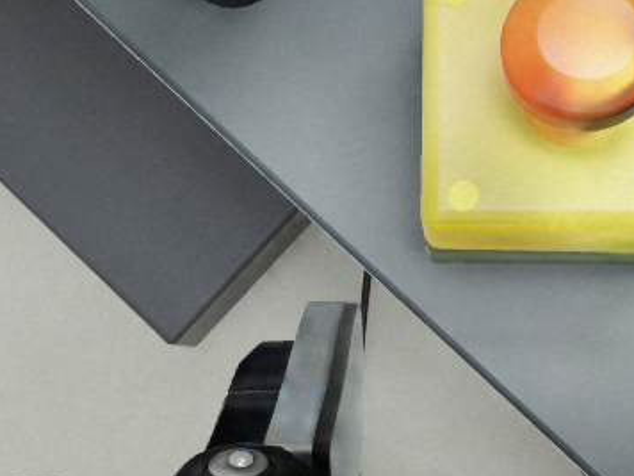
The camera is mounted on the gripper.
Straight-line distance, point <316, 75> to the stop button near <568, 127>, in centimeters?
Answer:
It comes to 11.0 cm.
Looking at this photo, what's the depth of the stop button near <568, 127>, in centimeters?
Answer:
About 27.9 cm.
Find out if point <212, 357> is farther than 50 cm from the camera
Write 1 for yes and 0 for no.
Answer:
1
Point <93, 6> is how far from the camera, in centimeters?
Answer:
Somewhere near 38.0 cm.
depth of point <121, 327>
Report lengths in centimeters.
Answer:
That's 113.8 cm.
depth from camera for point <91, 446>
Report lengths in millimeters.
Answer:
Around 1129 mm.
